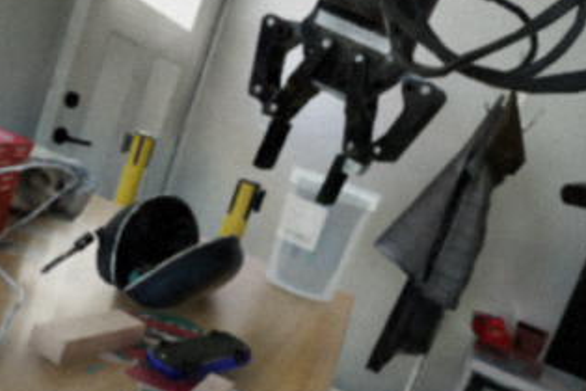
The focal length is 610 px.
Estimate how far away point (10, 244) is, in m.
0.51
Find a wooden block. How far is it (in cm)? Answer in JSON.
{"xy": [110, 326], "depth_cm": 37.5}
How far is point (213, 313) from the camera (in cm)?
52.2
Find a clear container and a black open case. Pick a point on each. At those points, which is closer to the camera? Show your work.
Clear container: pixel (309, 246), depth ~ 68.7 cm
Black open case: pixel (173, 222), depth ~ 60.7 cm
Comparison: 60.7 < 68.7
Answer: black open case
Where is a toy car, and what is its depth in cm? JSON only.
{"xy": [229, 354], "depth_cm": 38.7}
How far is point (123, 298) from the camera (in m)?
0.48
